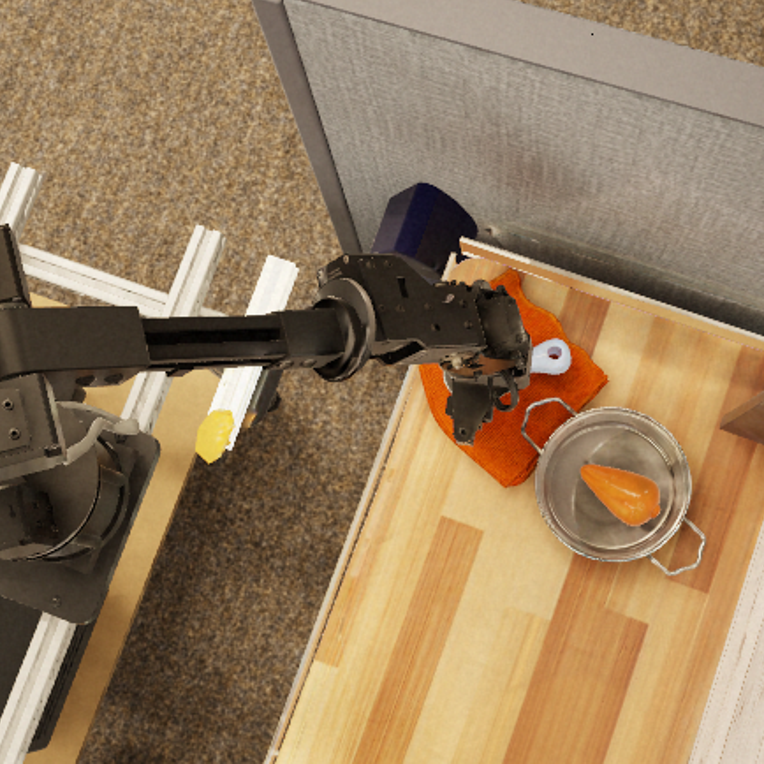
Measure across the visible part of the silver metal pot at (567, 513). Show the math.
Actual size ≈ 9.8 cm
Edges: (537, 503), (687, 468)
Apparent size = √((687 - 537)² + (503 - 468)²) = 154 px
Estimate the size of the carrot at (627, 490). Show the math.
Actual size ≈ 4.5 cm
Edges: (603, 466), (653, 517)
Apparent size = √((653 - 603)² + (517 - 466)²) = 71 px
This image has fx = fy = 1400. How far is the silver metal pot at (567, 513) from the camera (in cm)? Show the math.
Distance = focal length × actual size / apparent size = 1400 × 9.8 / 154 = 89.1 cm
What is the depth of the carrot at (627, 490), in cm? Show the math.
Distance = focal length × actual size / apparent size = 1400 × 4.5 / 71 = 88.7 cm
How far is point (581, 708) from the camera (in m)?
0.890
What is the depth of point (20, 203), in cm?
99.3
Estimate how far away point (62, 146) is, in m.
1.568
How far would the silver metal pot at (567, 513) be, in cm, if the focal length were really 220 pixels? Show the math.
Distance = focal length × actual size / apparent size = 220 × 9.8 / 154 = 14.0 cm
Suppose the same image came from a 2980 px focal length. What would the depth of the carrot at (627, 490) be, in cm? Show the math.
Distance = focal length × actual size / apparent size = 2980 × 4.5 / 71 = 188.9 cm
